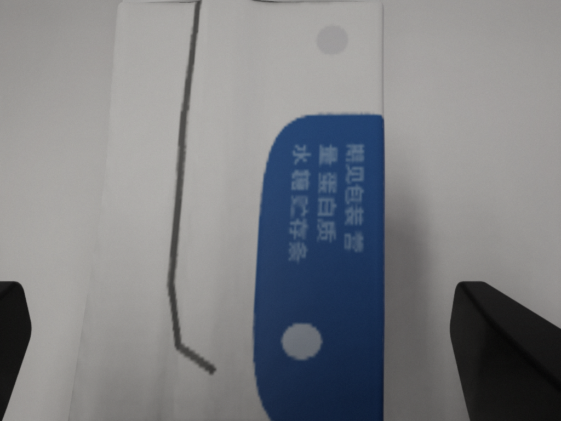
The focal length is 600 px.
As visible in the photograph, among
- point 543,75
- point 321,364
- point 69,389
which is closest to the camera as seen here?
point 321,364

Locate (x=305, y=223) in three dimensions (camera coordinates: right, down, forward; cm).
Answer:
(0.3, 0.2, 7.8)

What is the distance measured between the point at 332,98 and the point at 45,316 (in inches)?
5.24

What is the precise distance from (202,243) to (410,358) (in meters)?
0.12

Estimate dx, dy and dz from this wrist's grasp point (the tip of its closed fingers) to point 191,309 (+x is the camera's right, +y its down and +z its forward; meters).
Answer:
(-0.005, -0.004, -0.023)

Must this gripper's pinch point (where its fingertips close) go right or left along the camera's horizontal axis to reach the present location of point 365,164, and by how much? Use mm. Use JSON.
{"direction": "right", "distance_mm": 18}

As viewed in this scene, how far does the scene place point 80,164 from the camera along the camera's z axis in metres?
0.19

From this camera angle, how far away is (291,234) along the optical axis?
7.7 centimetres

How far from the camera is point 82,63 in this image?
0.663 ft

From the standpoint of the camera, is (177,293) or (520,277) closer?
(177,293)

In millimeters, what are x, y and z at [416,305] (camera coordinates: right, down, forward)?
(41, 28, 179)

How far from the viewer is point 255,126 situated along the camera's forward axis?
0.08m

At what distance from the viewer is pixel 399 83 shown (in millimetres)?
199

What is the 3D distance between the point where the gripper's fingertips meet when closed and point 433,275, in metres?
0.10

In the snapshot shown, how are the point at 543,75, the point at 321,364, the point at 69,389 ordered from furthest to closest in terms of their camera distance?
the point at 543,75 → the point at 69,389 → the point at 321,364

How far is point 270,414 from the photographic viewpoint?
7.1 centimetres

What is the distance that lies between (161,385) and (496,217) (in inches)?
5.56

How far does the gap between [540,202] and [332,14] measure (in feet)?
0.42

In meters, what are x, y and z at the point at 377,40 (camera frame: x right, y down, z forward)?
(0.014, -0.024, 0.084)

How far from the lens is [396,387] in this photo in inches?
6.80

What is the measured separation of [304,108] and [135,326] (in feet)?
0.12

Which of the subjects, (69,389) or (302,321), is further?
(69,389)

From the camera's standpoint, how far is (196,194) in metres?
0.08

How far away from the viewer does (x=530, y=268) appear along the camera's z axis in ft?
0.60

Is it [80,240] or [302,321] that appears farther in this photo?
[80,240]

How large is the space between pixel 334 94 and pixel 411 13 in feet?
0.46

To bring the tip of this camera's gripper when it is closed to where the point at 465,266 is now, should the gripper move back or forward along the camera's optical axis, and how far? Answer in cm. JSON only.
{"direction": "forward", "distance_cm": 8.5}
